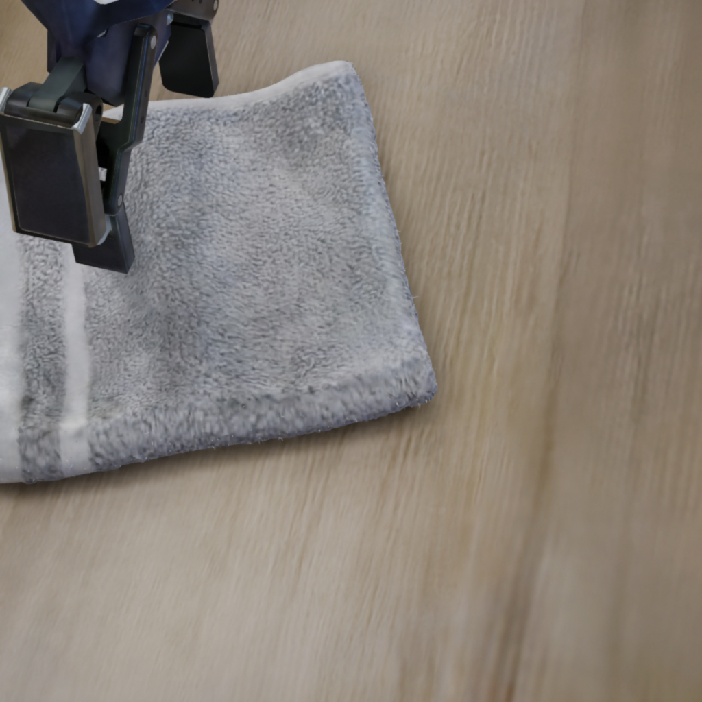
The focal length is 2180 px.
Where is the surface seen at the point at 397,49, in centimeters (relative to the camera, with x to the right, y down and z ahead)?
(2.0, -13.3, 96.6)

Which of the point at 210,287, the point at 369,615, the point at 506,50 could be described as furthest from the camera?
the point at 506,50

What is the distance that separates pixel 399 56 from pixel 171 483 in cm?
24.2

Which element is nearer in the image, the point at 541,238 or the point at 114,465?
the point at 114,465

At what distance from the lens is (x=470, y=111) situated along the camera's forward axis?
0.94 m

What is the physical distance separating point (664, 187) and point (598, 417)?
12.2 cm

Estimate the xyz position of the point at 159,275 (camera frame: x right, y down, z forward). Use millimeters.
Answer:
(-75, -30, 859)

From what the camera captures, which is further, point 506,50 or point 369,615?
point 506,50

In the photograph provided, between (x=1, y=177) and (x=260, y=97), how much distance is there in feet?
0.37

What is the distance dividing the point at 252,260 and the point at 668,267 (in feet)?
0.55

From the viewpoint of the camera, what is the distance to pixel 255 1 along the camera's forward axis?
99.2 centimetres

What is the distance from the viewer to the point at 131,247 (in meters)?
0.81

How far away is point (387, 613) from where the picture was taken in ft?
2.58

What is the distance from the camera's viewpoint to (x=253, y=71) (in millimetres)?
964

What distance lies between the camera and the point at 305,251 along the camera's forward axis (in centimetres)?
87.1

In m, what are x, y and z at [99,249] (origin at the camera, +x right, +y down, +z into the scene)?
(-0.093, -0.037, 0.804)

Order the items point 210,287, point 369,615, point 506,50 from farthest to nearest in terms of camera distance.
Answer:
point 506,50 > point 210,287 > point 369,615

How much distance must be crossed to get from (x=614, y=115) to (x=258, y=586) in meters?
0.27

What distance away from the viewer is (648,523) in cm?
80.2

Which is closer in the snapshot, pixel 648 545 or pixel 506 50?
pixel 648 545

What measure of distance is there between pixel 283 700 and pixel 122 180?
0.19 metres

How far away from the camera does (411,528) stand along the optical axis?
808 mm

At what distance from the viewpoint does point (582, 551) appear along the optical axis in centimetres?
79.7
